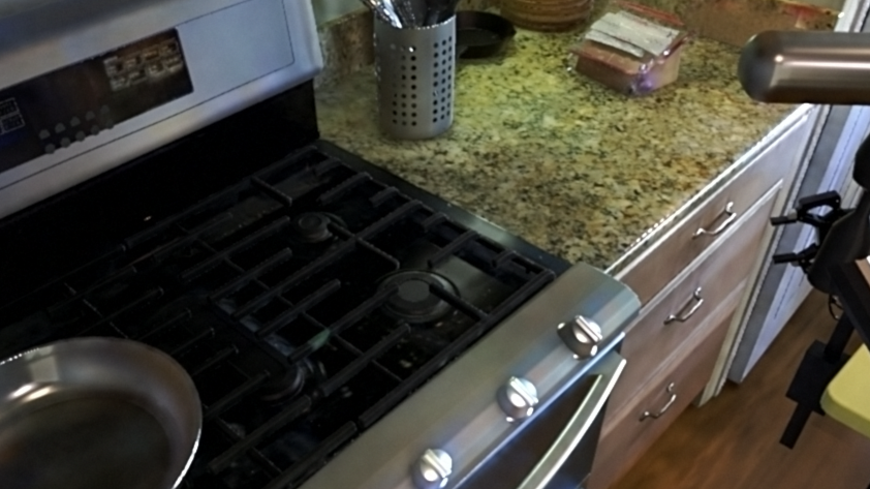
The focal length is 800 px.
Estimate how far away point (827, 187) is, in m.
1.725
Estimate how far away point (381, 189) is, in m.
1.137
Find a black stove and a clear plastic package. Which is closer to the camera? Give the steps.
Black stove: pixel (304, 350), depth ≈ 87.5 cm
Clear plastic package: pixel (635, 54), depth ≈ 130.6 cm
Depths: 87.5 < 130.6
Answer: black stove
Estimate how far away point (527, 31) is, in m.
1.537
